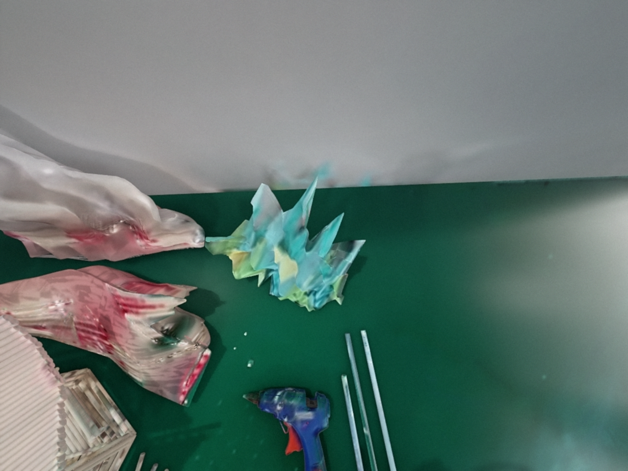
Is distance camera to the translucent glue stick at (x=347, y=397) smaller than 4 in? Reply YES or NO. NO
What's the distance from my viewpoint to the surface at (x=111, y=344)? The camera sees the surface at (x=111, y=344) at a depth of 9.2 in.
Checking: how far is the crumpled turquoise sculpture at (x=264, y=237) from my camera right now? The range from the camera to the crumpled turquoise sculpture at (x=264, y=237) is 10.9 in.
